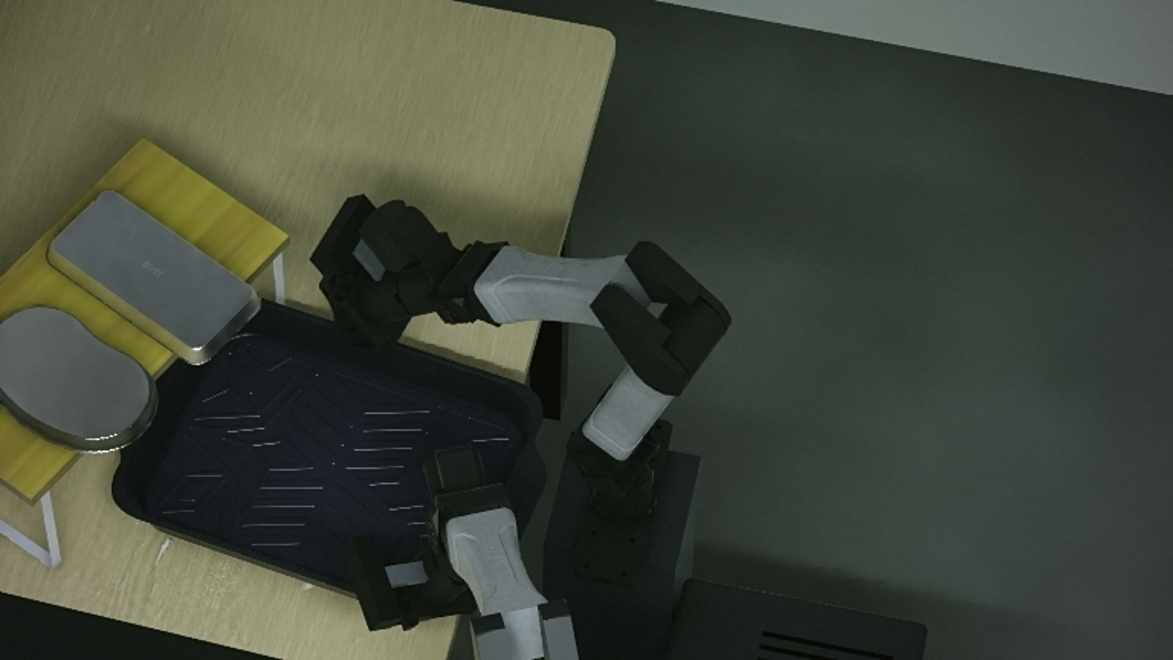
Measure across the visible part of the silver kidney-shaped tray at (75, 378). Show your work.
Physical span ≈ 12.0 cm
Opposite edges: (33, 433), (99, 339)
Span in pixels = √((99 − 33)² + (433 − 339)²) = 115 px
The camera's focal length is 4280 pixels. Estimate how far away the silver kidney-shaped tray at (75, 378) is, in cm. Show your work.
Distance from the camera = focal length × physical span / span in pixels = 4280 × 12.0 / 115 = 446.6 cm
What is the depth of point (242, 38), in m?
4.778
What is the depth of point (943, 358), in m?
5.443
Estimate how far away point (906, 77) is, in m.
5.674
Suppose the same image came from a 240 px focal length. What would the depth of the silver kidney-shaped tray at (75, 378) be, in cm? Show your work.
Distance from the camera = focal length × physical span / span in pixels = 240 × 12.0 / 115 = 25.0 cm
